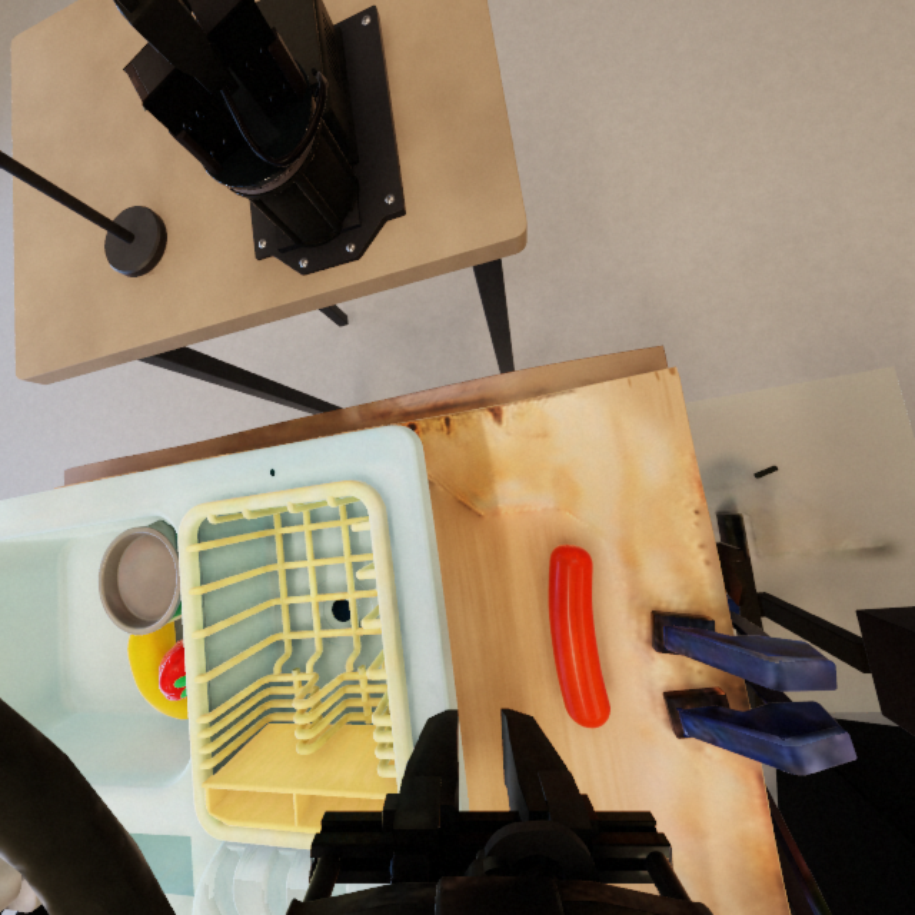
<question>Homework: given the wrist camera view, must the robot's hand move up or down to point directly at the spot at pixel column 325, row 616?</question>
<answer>up</answer>
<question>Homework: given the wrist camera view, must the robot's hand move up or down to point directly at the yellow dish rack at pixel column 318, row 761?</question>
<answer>down</answer>
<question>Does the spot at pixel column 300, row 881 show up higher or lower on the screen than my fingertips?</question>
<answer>lower</answer>
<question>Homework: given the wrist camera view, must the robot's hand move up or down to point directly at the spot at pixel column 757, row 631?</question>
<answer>up</answer>
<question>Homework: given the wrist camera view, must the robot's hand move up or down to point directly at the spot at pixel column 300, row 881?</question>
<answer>down</answer>
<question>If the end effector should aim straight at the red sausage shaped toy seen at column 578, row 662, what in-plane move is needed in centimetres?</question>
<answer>right 6.4 cm, up 0.0 cm</answer>
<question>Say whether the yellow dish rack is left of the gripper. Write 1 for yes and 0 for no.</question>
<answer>1</answer>
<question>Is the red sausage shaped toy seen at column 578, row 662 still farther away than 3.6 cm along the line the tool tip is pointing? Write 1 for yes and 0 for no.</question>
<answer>1</answer>
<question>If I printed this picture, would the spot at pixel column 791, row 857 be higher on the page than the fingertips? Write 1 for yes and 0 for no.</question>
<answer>0</answer>
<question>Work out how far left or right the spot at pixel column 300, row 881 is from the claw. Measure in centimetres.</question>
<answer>left 8.6 cm</answer>
